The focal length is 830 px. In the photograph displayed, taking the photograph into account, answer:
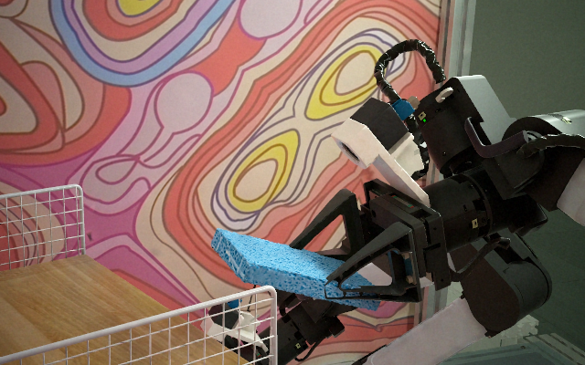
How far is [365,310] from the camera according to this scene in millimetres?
1458

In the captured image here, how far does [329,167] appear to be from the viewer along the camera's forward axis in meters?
1.347

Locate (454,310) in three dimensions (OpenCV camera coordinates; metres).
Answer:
(0.193, 0.153, 0.988)

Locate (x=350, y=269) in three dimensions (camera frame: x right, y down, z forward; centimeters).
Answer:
(4.3, 6.5, 61.7)

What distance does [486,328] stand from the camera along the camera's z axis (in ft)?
3.107

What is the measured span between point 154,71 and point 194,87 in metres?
0.063

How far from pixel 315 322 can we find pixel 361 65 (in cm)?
43.2

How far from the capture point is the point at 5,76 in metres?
1.125

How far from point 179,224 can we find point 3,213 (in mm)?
257

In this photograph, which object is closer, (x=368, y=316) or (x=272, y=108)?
(x=272, y=108)

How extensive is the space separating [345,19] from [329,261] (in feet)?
2.273

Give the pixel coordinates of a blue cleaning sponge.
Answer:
(269, 271)

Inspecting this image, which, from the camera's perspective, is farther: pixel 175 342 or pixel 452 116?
pixel 452 116

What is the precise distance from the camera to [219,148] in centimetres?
126.5

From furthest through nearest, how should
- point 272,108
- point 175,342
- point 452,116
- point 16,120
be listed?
point 272,108 > point 16,120 > point 452,116 > point 175,342

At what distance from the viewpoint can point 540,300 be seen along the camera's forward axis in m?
0.964

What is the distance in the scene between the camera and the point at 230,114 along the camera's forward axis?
4.124 ft

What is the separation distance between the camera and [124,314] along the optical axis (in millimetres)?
642

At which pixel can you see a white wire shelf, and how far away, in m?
(40, 297), 0.669 m
